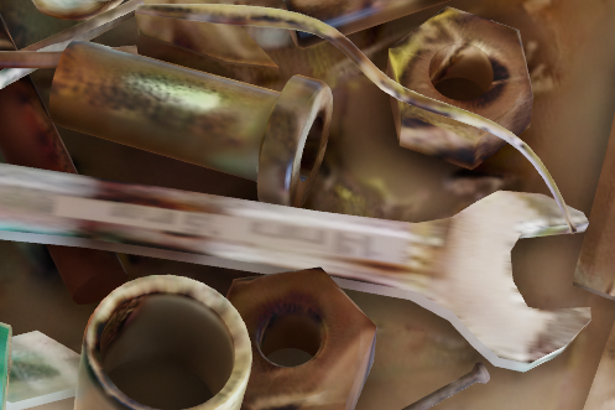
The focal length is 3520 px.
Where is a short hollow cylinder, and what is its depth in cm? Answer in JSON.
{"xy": [166, 403], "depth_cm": 62.2}
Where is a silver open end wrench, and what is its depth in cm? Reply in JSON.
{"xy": [50, 209], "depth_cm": 63.3}
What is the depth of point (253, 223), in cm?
63.9
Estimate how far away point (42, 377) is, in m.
0.626
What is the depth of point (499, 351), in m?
0.638
